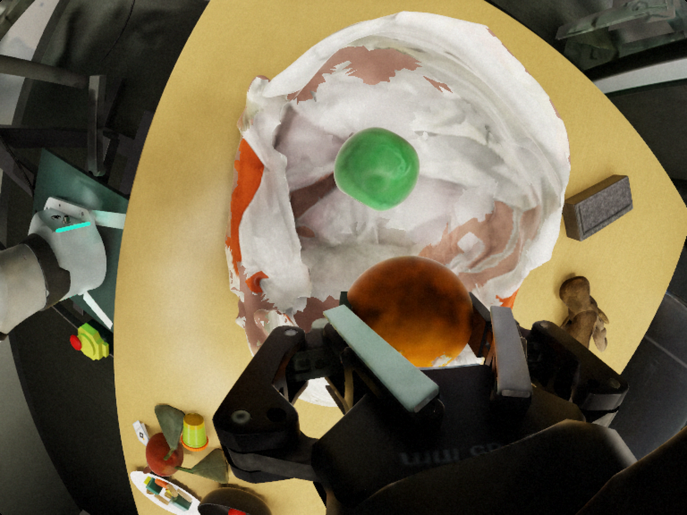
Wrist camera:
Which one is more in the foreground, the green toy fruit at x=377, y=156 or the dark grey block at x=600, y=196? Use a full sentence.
Looking at the green toy fruit at x=377, y=156 and the dark grey block at x=600, y=196, the camera sits closer to the green toy fruit.

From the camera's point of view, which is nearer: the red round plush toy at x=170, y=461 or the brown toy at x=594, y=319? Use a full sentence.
The nearer to the camera, of the red round plush toy at x=170, y=461 and the brown toy at x=594, y=319, is the brown toy.

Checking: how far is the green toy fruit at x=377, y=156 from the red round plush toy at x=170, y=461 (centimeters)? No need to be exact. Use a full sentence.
The direct distance between the green toy fruit at x=377, y=156 and the red round plush toy at x=170, y=461 works out to 58 cm.

